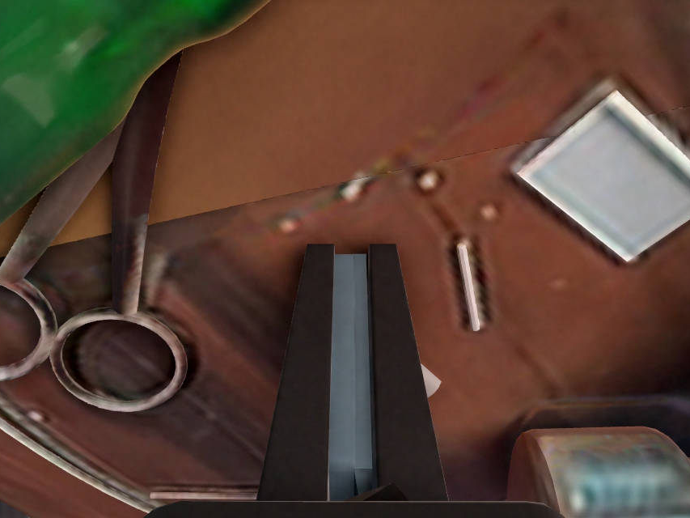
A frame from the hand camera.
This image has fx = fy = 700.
<question>Quick one: depth of the pale rectangular block @ (657, 184)?</question>
<answer>Around 0.099 m.</answer>
<question>Please compare pixel (540, 396) and pixel (633, 151) and say which is nearer to the camera.</question>
<answer>That's pixel (633, 151).</answer>
<question>Depth-wise, which is further back, pixel (253, 446) or pixel (654, 233)?</question>
<answer>It would be pixel (253, 446).</answer>
<question>What's the range from the camera to pixel (402, 263)?</question>
<answer>Approximately 0.112 m.</answer>
<question>Check whether the distance from the camera to the metal scissors @ (129, 176) is below 0.21 m.</question>
<answer>Yes</answer>
